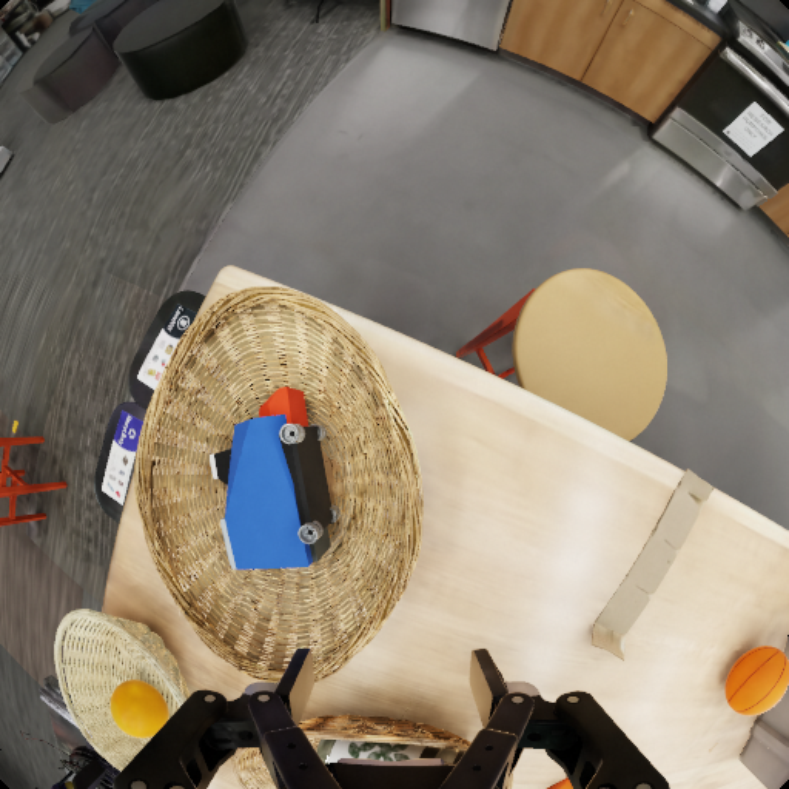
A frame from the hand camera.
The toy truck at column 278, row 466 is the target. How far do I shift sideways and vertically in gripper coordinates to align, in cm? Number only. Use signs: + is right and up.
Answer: [-6.4, 8.8]
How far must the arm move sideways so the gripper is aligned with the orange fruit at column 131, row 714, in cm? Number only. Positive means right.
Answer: -22.0
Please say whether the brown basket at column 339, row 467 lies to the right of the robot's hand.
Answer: No.
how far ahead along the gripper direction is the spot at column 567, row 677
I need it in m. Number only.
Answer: 0.111
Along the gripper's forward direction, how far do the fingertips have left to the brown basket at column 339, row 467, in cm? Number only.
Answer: 10.2
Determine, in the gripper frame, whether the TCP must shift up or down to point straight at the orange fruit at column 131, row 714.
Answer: down
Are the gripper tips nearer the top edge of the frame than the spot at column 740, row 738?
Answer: Yes.
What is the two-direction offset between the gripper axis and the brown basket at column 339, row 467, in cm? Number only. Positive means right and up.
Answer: [-3.6, 8.3]
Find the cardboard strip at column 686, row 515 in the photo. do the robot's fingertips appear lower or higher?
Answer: Lower.
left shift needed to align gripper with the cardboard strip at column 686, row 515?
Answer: No.
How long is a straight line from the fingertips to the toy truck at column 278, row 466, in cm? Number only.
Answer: 11.8
